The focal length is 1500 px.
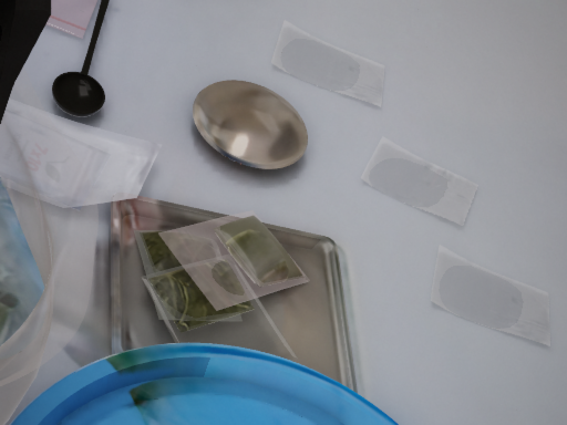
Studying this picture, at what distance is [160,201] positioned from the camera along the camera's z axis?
1.033 metres

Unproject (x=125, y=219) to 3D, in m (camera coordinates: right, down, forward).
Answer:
(-0.108, 0.005, 1.024)

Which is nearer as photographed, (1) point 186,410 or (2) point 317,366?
(1) point 186,410

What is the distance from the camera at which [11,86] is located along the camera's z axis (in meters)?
0.741

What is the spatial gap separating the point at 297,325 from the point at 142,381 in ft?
0.473

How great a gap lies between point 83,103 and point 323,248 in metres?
0.203

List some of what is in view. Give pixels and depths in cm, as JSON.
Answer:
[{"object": "black long handled spoon", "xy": [76, 99], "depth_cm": 108.8}, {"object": "clear flat packet", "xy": [455, 283], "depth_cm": 110.4}, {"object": "small steel bowl", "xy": [236, 125], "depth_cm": 113.0}]

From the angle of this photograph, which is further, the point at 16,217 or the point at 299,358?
the point at 299,358

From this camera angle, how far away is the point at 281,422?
3.030 ft

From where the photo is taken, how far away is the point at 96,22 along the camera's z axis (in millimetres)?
1142

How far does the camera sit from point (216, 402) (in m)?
0.915

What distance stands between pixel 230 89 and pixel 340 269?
6.84 inches

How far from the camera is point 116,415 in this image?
0.883 metres

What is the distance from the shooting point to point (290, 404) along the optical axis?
3.099 feet

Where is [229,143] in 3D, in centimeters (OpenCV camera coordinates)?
(-4.0, -5.1, 111.5)

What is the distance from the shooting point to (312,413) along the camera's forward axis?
0.946m

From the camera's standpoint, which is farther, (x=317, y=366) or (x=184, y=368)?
(x=317, y=366)

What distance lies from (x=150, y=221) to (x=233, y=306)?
93 mm
